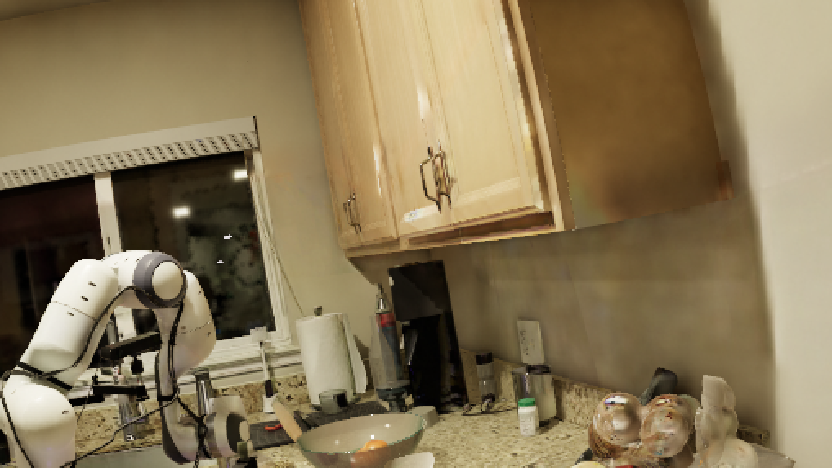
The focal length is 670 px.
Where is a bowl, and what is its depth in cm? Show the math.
Location: (334, 455)
Endpoints: (306, 458), (421, 438)
Size in pixels = sqrt((421 - 306)^2 + (458 - 438)^2) = 117 px
Real size: about 24.3 cm
Distance from the camera = focal length * real size / size in pixels = 670 * 24.3 / 117 = 139.2 cm
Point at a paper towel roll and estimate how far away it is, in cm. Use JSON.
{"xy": [326, 347], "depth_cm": 210.7}
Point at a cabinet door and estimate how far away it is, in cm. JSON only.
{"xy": [487, 118], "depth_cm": 100.6}
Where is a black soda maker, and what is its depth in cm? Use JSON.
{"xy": [443, 362], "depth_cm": 181.2}
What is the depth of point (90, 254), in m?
2.213
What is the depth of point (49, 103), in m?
2.160
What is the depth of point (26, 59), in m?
2.151
